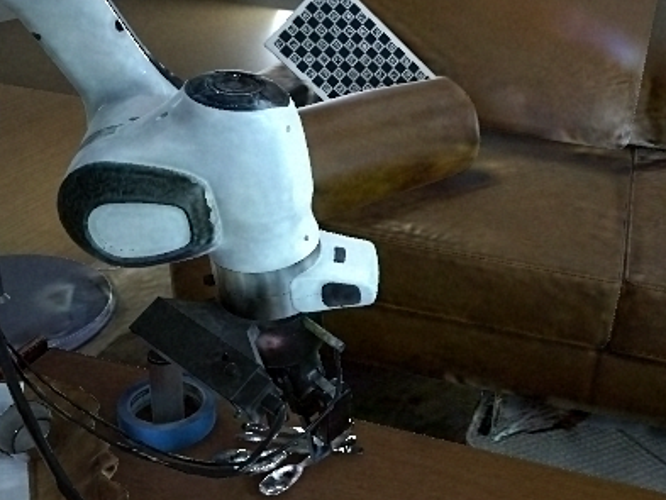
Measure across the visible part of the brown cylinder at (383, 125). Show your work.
Physical span ≈ 17.7 cm
Edge pixels: (373, 88), (402, 193)
Apparent span = √((402 − 373)² + (193 − 88)²) = 109 px
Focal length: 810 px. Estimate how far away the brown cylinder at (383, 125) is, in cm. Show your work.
Depth = focal length × physical span / apparent span = 810 × 17.7 / 109 = 131.5 cm
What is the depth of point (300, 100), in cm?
154.2
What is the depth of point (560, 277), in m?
1.24
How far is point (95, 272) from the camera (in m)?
1.89
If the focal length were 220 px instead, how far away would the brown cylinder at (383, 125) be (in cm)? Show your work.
Depth = focal length × physical span / apparent span = 220 × 17.7 / 109 = 35.7 cm
